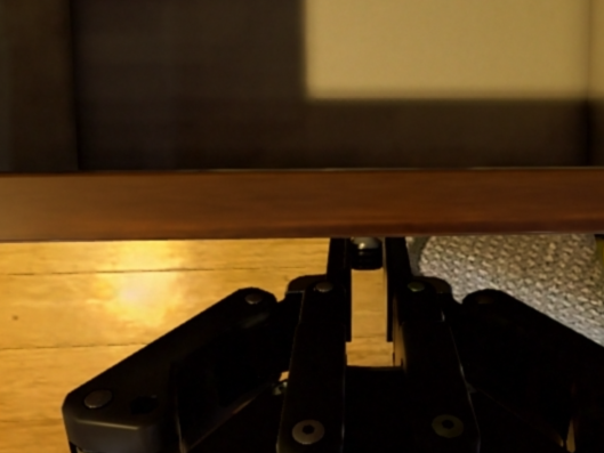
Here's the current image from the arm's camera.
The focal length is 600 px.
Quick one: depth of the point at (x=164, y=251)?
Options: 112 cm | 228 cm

112 cm

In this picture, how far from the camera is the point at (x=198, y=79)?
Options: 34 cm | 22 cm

34 cm

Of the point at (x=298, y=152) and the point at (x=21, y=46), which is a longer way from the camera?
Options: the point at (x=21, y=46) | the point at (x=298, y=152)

the point at (x=298, y=152)

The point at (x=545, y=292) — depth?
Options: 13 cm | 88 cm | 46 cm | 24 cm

88 cm

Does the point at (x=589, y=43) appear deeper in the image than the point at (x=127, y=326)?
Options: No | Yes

No

